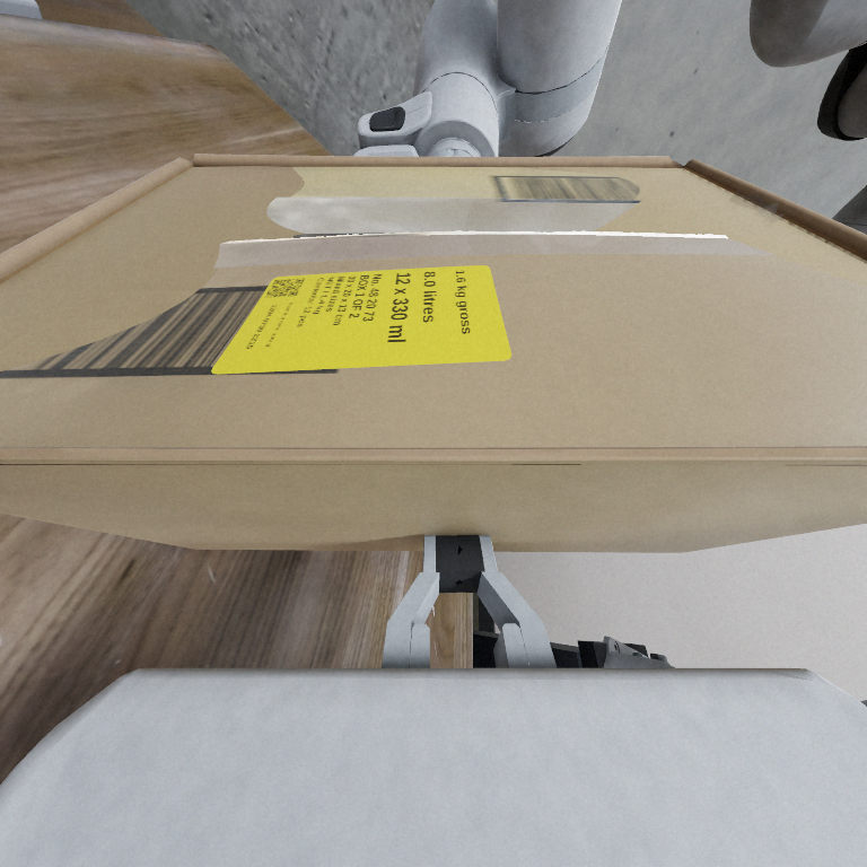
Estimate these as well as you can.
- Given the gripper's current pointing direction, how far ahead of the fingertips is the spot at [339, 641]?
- 1.2 cm
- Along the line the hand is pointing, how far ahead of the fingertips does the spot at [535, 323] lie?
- 0.8 cm
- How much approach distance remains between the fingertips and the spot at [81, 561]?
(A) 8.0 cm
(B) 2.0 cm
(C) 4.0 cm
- (B)
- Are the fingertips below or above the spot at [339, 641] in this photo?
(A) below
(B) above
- (B)
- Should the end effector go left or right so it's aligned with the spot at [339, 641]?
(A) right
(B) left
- (B)
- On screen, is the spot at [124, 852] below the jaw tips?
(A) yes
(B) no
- (A)
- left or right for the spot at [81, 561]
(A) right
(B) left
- (B)
